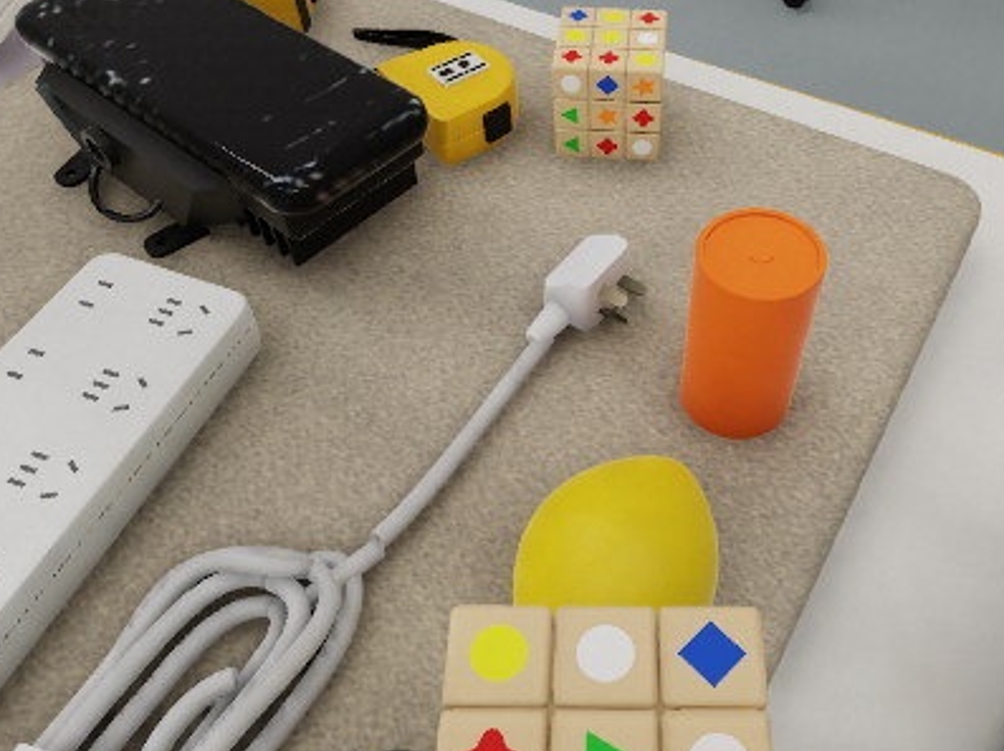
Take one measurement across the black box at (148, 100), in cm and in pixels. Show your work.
True span ≈ 20.8 cm
Edge pixels: (15, 28), (365, 219)
Span in pixels = sqrt((365 - 15)^2 + (219 - 28)^2) = 399 px
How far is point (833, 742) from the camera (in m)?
0.37
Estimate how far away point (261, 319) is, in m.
0.43
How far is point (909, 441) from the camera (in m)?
0.45
